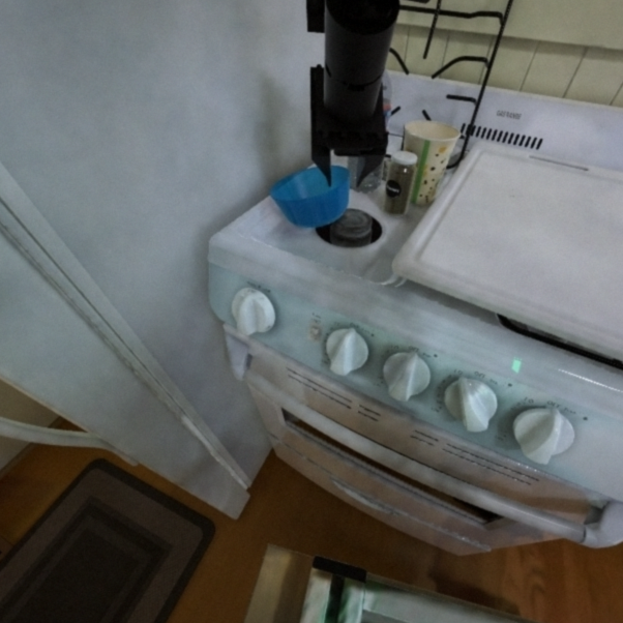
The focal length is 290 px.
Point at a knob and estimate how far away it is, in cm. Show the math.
Position in the image: (251, 320)
Opposite edges: (245, 287), (260, 332)
Size in the image = sqrt((260 - 245)^2 + (332 - 287)^2) = 47 px
Real size: about 5.8 cm
Distance = focal length * real size / size in the image = 290 * 5.8 / 47 = 35.8 cm
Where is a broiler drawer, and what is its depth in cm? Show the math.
Position in the image: (427, 532)
Opposite edges: (274, 449), (471, 553)
Size in the image = sqrt((471 - 274)^2 + (553 - 449)^2) = 223 px
Real size: about 58.7 cm
Distance = focal length * real size / size in the image = 290 * 58.7 / 223 = 76.3 cm
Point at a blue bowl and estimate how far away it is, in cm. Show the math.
Position in the image: (325, 205)
Opposite edges: (274, 199), (348, 195)
Size in the image = sqrt((348 - 274)^2 + (199 - 195)^2) = 74 px
Real size: about 10.2 cm
Distance = focal length * real size / size in the image = 290 * 10.2 / 74 = 40.0 cm
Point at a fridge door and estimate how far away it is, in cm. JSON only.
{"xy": [81, 383], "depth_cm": 31.2}
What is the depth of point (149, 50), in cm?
28.2
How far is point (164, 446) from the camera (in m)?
0.470
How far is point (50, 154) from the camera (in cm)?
24.0
